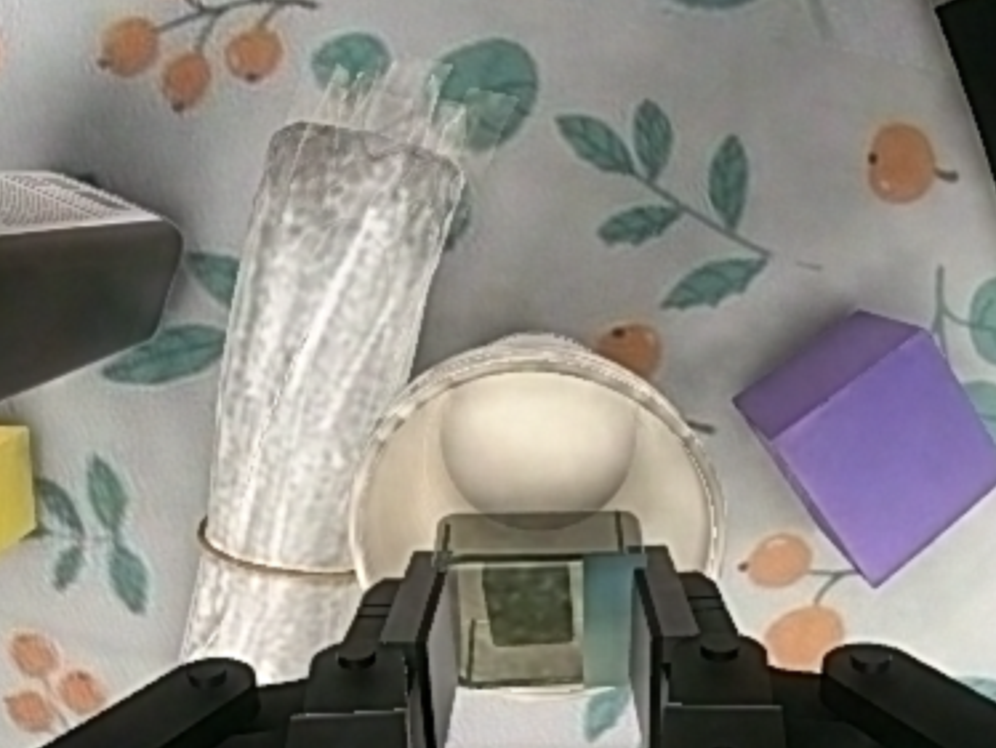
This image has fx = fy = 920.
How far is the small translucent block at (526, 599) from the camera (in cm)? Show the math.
Actual size ~ 2.9 cm
Opposite edges: (450, 601), (631, 598)
Apparent size = sqrt((631 - 450)**2 + (601 - 598)**2) = 181 px
Distance from the camera = focal length * actual size / apparent size = 920 * 2.9 / 181 = 14.7 cm
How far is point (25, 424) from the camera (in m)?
0.274
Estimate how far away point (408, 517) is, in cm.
21.5
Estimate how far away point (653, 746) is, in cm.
12.1
